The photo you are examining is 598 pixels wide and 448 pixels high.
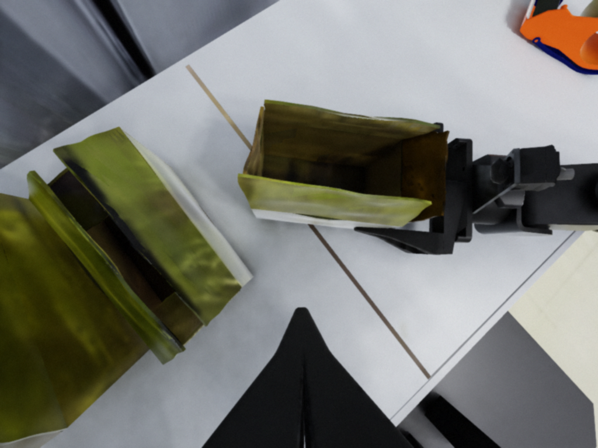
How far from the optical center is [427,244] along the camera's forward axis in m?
0.233

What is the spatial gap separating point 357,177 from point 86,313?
0.962 ft

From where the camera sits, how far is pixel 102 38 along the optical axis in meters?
0.271

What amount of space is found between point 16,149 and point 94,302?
0.801 ft

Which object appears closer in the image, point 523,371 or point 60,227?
point 60,227

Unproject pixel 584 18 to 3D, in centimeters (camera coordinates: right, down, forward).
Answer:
(36.1, -25.9, 31.5)

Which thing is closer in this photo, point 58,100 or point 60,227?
point 60,227

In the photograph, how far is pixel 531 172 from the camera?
16.8 centimetres

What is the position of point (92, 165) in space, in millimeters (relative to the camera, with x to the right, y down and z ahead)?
(-140, -40, 169)

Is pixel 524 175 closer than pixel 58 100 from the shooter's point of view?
Yes

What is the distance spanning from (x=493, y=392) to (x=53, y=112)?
890mm

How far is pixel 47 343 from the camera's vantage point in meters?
0.155

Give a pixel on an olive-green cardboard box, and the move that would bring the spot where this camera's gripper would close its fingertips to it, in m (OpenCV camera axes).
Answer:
[313,181], offset (0.017, -0.092, 0.195)

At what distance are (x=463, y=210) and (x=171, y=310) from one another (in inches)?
10.78

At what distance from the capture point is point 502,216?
24.8 centimetres

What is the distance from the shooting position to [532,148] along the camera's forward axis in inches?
6.65

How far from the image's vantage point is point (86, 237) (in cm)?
15.8

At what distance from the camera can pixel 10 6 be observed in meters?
0.197

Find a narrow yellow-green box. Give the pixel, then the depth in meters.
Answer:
[121,198], 0.172 meters
